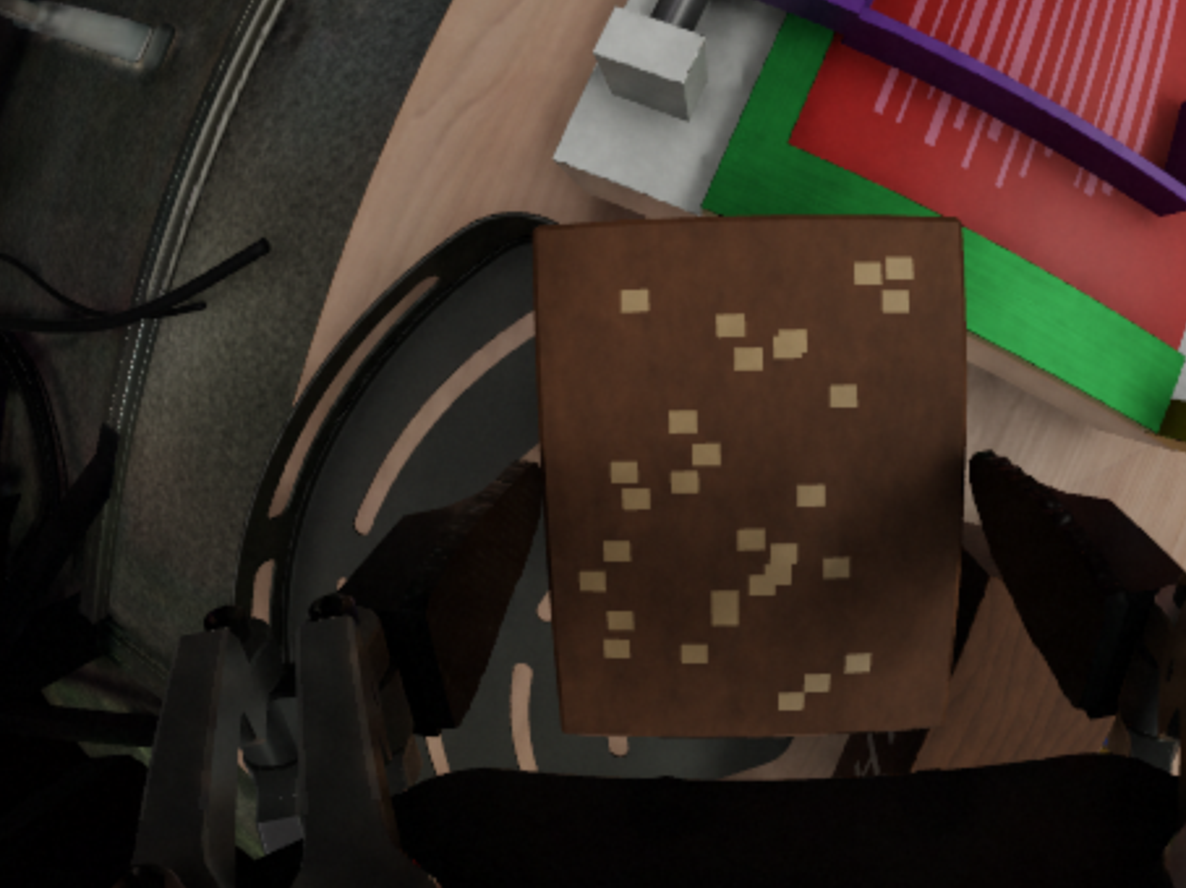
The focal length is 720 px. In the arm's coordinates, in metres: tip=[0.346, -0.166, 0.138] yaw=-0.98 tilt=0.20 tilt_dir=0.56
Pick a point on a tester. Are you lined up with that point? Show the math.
Tester: pixel (717, 61)
Where the gripper would land: (737, 412)
Gap right in the picture ≈ -0.004 m
Gap up in the picture ≈ 0.106 m
Picture right, in the arm's axes = (cos(yaw), sin(yaw)) = (cos(-0.98), sin(-0.98)) = (0.557, -0.830)
Picture up, in the arm's axes = (-sin(yaw), cos(yaw)) = (0.830, 0.557)
Move = gap right × picture right + gap up × picture up = -0.004 × (0.557, -0.830) + 0.106 × (0.830, 0.557) = (0.086, 0.062) m
Goal = tip + move = (0.346, -0.166) + (0.086, 0.062) = (0.432, -0.104) m
Distance to move = √(0.086² + 0.062²) = 0.106 m
Lined up (within 0.02 m)? 0.106 ≥ 0.02, so no
